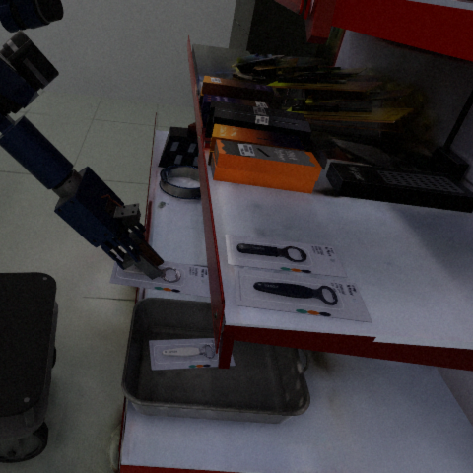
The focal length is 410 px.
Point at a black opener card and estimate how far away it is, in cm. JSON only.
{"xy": [263, 283], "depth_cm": 50.4}
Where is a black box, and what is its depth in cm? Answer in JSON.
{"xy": [287, 126], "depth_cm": 82.5}
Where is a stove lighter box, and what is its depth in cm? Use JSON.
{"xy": [225, 150], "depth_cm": 71.7}
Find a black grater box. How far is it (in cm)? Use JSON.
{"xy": [395, 191], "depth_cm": 73.9}
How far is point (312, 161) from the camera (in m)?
0.73
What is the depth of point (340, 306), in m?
0.50
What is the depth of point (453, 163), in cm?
81.8
